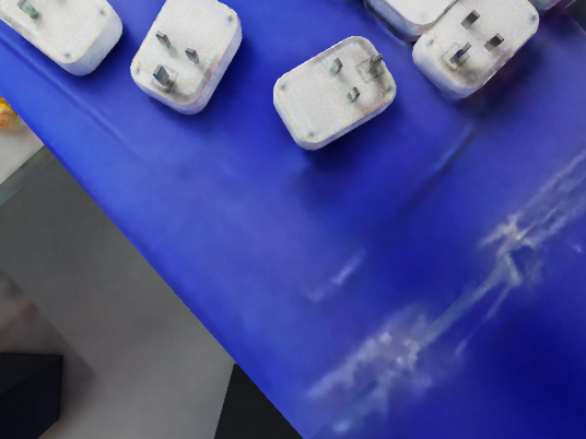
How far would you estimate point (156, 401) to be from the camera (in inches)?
43.80

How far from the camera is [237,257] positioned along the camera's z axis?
0.375m

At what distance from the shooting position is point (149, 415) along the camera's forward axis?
1111mm

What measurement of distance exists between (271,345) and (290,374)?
0.025 meters

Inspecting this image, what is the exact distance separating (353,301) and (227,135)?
0.156 metres

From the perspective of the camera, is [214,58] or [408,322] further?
[408,322]

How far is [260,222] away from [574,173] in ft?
0.785

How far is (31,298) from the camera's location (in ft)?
3.619

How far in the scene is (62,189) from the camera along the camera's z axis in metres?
1.110

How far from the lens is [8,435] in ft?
2.879

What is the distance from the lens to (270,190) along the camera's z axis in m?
0.376

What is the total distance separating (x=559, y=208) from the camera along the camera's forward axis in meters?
0.386

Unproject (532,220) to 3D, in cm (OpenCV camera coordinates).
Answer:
(18.0, 0.0, 38.5)

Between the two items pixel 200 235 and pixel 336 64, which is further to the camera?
pixel 200 235

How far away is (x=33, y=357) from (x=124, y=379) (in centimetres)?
19.8

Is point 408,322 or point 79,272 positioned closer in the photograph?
point 408,322

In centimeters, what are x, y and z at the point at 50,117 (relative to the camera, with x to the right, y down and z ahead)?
(-18.2, -7.7, 37.0)

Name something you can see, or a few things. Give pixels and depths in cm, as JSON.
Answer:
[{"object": "white electrical adapter", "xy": [483, 8], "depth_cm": 35.3}]
